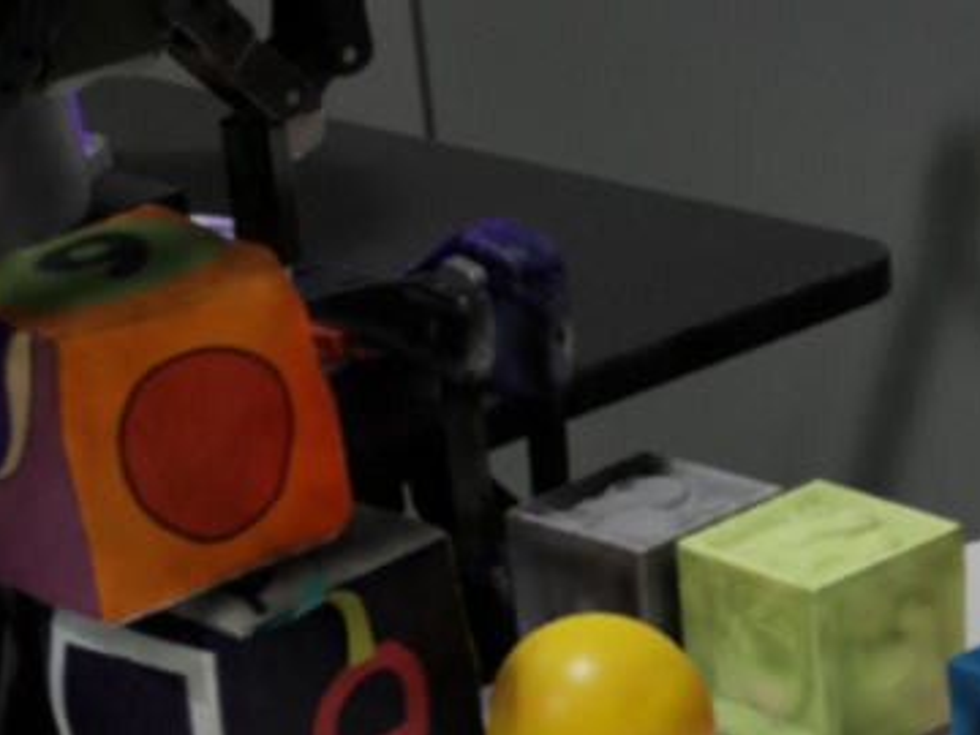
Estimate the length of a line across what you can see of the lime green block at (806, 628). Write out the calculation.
Actual size ~ 7.4 cm
Edge pixels: (683, 628), (966, 628)
Apparent size = 966 - 683 = 283 px
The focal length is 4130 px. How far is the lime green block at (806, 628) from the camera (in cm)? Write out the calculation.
Depth = focal length * actual size / apparent size = 4130 * 7.4 / 283 = 108.0 cm
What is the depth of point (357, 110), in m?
2.783
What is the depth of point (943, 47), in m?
2.334
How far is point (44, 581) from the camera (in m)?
1.002
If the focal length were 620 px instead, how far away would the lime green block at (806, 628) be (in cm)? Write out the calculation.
Depth = focal length * actual size / apparent size = 620 * 7.4 / 283 = 16.2 cm
